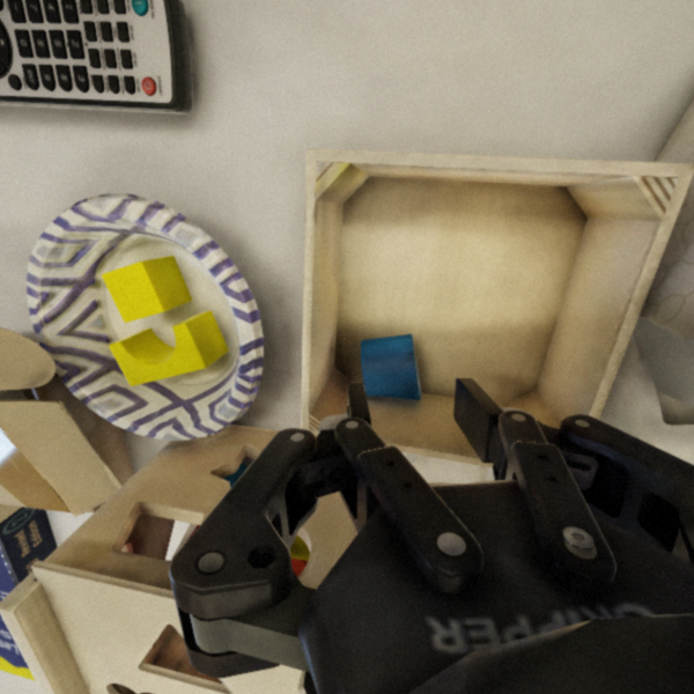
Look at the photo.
Q: Which of pixel (257,649) and the blue block at (391,357) is at the front, depth-wise?
A: pixel (257,649)
Q: How far off is the yellow block at (197,346) from whoever took this picture? Measure in centimeters.
A: around 21.4 centimetres
Q: Measure the yellow cube at (153,285) to the yellow block at (197,346), straight line. Measure in centimeters.
A: around 4.2 centimetres
Q: Judge whether the yellow cube at (153,285) lies more than 9 centimetres away from the camera.
A: yes
Q: Distance from camera: which is greater, pixel (48,234) or pixel (132,654)?
A: pixel (48,234)
Q: closest to cam between pixel (487,546) and pixel (238,236)?
A: pixel (487,546)
Q: Report the depth value at pixel (504,132). Measure in centimeters.
A: around 17.5 centimetres
